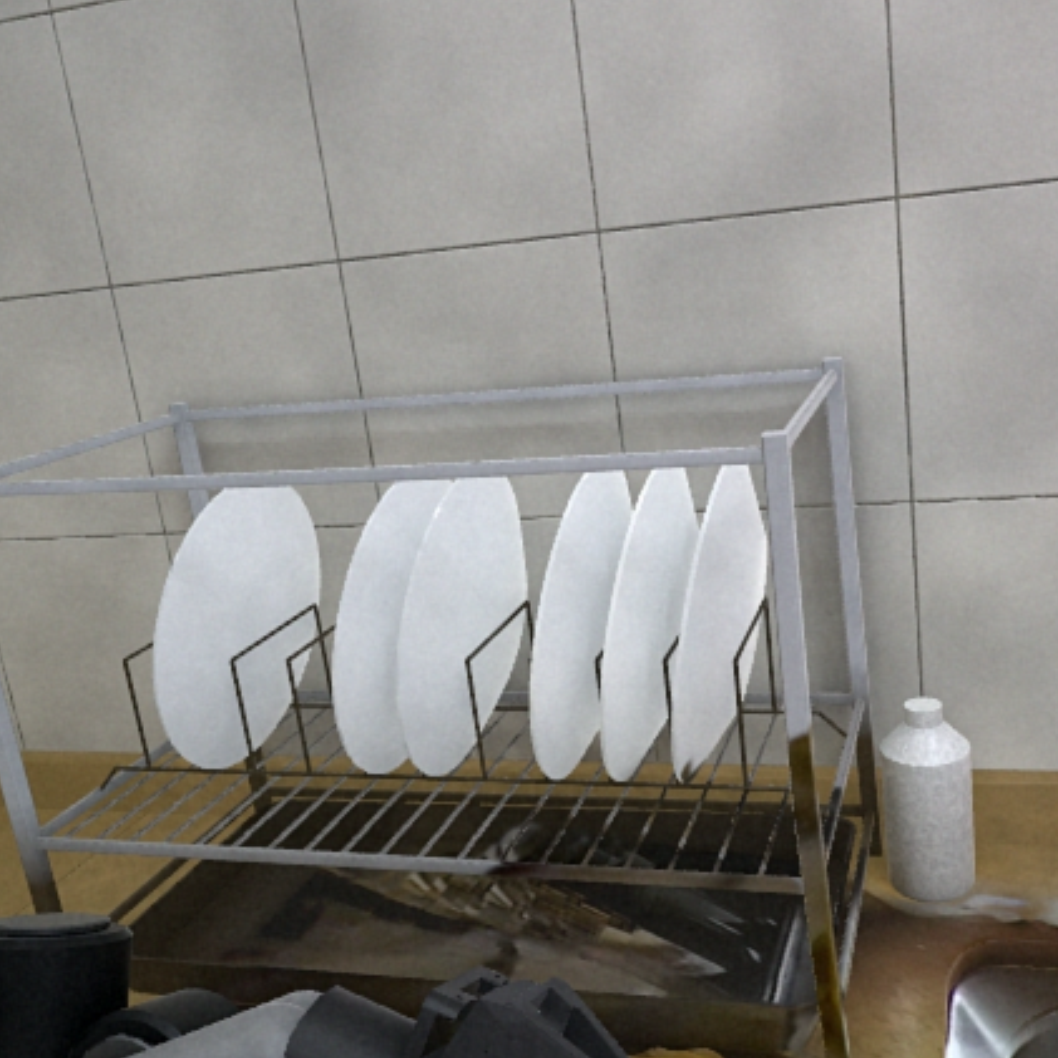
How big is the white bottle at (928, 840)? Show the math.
Real span ≈ 11.7 cm
Opposite edges: (924, 729), (931, 901)
Apparent span = sqrt((931 - 924)^2 + (901 - 729)^2) = 172 px
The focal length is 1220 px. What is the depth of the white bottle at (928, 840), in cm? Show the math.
Depth = focal length * real span / apparent span = 1220 * 11.7 / 172 = 83.0 cm
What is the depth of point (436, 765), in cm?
75.2
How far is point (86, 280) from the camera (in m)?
0.956
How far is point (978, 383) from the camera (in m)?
0.795
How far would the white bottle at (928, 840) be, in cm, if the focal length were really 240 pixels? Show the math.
Depth = focal length * real span / apparent span = 240 * 11.7 / 172 = 16.3 cm
